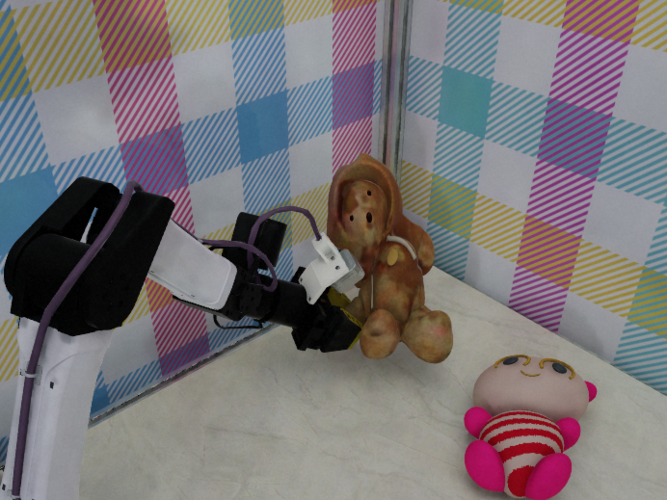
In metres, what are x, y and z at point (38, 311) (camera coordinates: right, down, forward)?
(-0.243, 0.051, 0.549)

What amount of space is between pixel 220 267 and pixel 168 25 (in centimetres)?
30.2

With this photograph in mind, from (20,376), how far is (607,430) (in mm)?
705

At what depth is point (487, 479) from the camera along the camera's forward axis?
78.2 centimetres

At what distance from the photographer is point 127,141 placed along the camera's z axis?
32.41 inches

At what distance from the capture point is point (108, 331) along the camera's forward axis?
558 millimetres

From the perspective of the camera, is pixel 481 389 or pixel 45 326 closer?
pixel 45 326

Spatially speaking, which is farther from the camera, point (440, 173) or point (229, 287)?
point (440, 173)

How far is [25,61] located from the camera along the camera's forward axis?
0.701m

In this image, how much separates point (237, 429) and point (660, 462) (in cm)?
51.6

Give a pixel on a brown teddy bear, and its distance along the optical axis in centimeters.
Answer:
[400,288], 88.7 centimeters

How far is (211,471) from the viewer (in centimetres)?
82.4

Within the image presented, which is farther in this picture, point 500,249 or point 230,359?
point 500,249

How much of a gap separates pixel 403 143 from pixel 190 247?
0.573m

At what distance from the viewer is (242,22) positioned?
2.849 feet

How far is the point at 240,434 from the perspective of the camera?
874mm

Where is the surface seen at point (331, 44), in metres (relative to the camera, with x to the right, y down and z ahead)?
(-0.004, -0.293, 0.988)

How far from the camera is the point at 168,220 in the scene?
0.581m
